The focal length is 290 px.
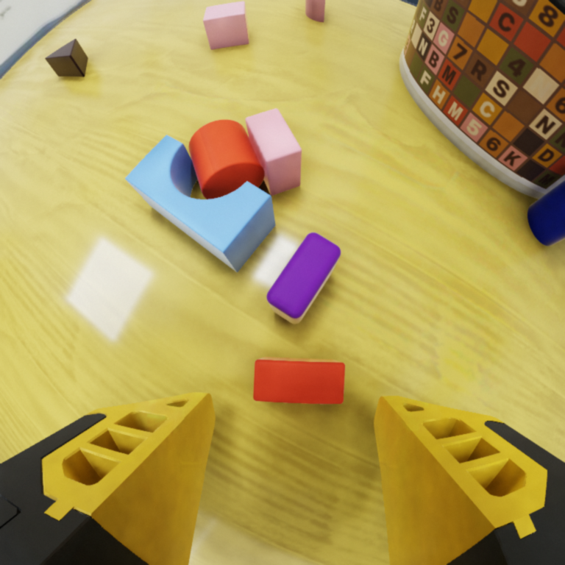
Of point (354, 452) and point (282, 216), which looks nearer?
point (354, 452)

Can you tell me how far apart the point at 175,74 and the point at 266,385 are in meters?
0.208

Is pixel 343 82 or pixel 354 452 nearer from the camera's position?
pixel 354 452

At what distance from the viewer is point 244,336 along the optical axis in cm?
12.2

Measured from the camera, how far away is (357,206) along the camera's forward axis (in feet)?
0.437

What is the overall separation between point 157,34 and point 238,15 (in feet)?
0.340

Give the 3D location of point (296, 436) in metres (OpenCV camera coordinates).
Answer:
(0.006, 0.065, 0.112)

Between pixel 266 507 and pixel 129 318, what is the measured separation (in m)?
0.108

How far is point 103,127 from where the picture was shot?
155 mm

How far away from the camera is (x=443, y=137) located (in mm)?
142

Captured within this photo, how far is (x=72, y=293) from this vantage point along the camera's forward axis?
12.9 cm

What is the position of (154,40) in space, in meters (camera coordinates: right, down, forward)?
(-0.113, -0.214, 0.179)

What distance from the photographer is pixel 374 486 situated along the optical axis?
0.104 metres

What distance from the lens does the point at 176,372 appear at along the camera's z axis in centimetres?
11.9

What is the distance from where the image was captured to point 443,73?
114 mm

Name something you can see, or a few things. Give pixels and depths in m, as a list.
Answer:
- dark brown triangle block [75, 56]: 0.155 m
- small purple block [301, 271]: 0.097 m
- pink cube [224, 21]: 0.144 m
- small red block [298, 388]: 0.089 m
- blue arch block [240, 225]: 0.102 m
- small pink block [273, 128]: 0.111 m

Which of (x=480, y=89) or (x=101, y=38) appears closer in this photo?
(x=480, y=89)
